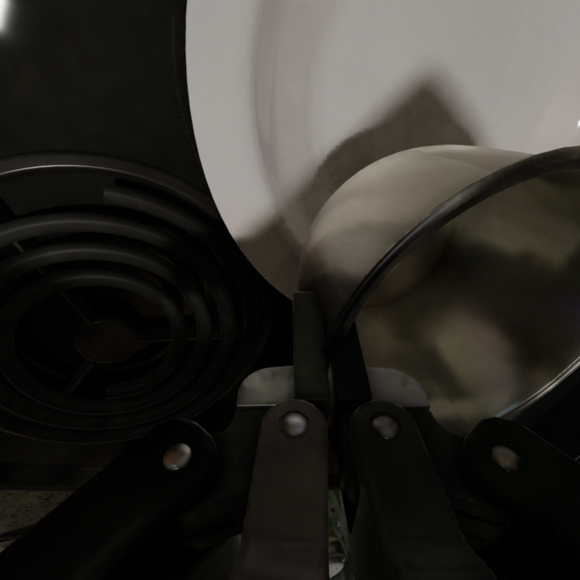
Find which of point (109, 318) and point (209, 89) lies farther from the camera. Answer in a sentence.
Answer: My answer is point (109, 318).
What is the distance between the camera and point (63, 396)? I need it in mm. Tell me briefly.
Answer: Close to 190 mm.
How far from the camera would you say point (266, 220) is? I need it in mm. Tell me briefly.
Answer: Maybe 144 mm.
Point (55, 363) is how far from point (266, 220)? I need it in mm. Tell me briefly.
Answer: Roughly 143 mm in a straight line.
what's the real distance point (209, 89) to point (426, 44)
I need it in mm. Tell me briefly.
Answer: Straight line: 104 mm.
